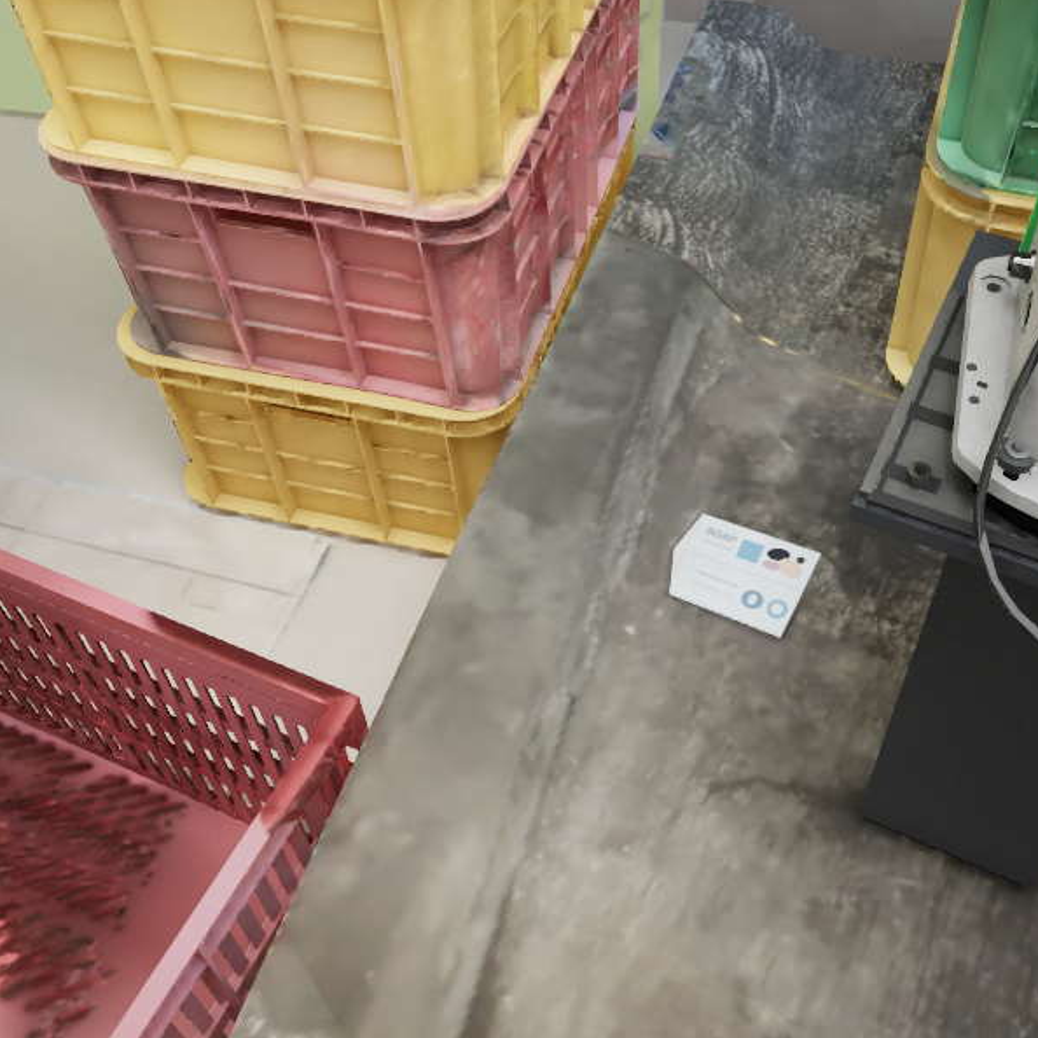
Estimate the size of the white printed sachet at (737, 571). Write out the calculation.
True span ≈ 11.9 cm
Edges: (674, 547), (800, 595)
Span in the image = √((800 - 674)² + (595 - 547)²) = 135 px
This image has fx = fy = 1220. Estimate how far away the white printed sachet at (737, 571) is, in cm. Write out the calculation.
Depth = focal length × true span / span in the image = 1220 × 11.9 / 135 = 107.5 cm
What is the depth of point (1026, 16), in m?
0.913
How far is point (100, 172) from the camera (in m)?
1.118
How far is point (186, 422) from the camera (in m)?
1.364
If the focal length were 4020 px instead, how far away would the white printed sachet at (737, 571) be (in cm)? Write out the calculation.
Depth = focal length × true span / span in the image = 4020 × 11.9 / 135 = 354.4 cm
